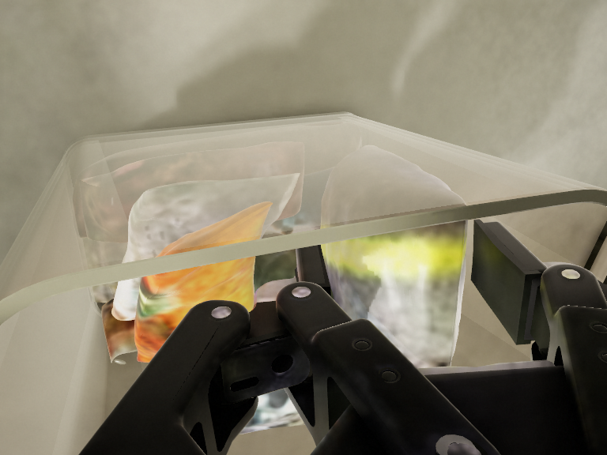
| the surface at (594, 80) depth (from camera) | 30cm |
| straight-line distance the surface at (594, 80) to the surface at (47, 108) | 29cm |
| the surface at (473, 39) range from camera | 27cm |
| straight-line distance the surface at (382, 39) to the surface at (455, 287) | 14cm |
